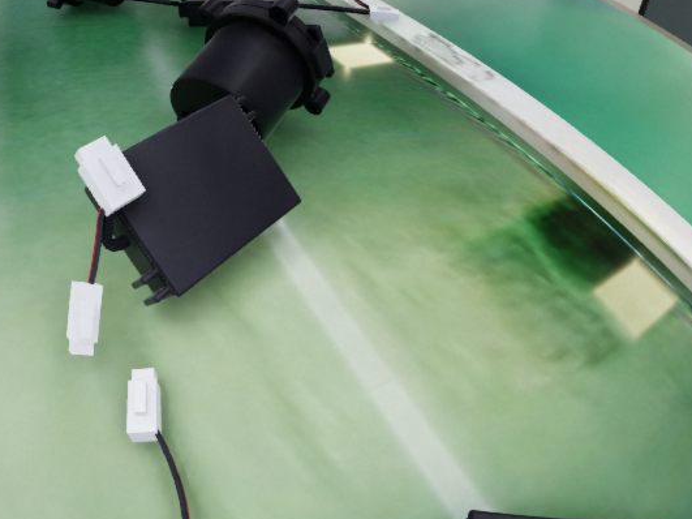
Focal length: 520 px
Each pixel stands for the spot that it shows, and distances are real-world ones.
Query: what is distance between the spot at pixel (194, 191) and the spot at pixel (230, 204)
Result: Around 0.6 inches.
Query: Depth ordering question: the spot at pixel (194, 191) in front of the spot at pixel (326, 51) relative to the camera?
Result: Yep
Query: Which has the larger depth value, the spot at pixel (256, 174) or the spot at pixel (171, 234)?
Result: Probably the spot at pixel (256, 174).
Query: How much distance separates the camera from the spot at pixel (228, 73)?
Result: Looks like 8.8 inches.
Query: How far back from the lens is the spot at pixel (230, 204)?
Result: 7.9 inches, roughly.
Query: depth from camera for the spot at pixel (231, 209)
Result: Roughly 7.9 inches.
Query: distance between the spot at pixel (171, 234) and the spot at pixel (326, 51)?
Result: About 5.2 inches apart.
